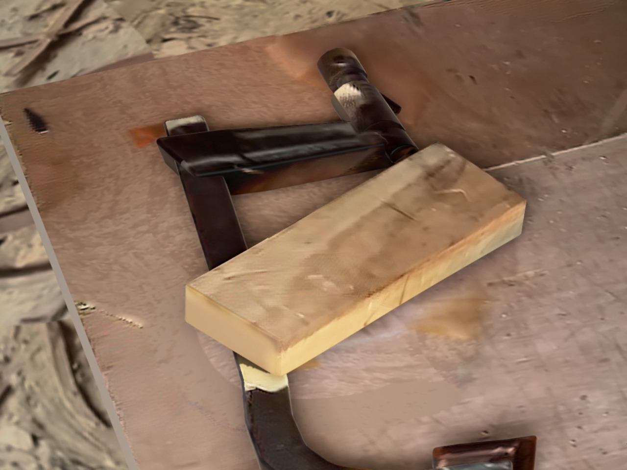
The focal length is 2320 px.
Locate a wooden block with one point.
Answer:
[268,319]

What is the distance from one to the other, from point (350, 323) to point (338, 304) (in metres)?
0.01

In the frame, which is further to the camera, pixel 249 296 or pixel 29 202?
pixel 29 202

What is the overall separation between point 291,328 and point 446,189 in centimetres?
13.3

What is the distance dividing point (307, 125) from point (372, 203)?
9.2cm

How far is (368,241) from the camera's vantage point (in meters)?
1.08

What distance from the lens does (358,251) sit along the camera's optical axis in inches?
42.26

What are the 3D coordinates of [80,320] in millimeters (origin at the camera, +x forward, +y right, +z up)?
(1089, -109, -40)

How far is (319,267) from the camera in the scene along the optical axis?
3.484 ft

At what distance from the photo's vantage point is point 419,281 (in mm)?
1078

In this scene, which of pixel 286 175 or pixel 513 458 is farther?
pixel 286 175

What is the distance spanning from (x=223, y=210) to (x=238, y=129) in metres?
0.07

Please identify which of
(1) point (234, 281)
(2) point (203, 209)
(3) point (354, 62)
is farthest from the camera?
(3) point (354, 62)

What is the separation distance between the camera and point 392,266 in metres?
1.07

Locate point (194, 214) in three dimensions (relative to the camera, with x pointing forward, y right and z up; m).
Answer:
(1.125, -0.058, 0.010)

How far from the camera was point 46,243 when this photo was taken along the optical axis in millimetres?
1152

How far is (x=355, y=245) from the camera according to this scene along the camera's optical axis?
1077mm

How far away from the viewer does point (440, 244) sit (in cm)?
108.3
